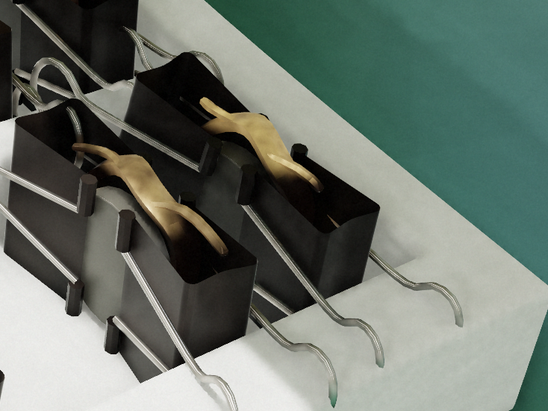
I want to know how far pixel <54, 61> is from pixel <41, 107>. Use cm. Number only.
1.5
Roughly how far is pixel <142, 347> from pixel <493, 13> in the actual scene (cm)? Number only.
26.1
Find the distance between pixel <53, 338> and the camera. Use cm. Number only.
51.2
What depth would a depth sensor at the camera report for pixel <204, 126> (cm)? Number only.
52.6
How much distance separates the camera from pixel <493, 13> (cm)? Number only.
70.8
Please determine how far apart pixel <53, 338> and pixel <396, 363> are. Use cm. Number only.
8.8
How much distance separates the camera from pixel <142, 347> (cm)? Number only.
49.4
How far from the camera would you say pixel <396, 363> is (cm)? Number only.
48.9
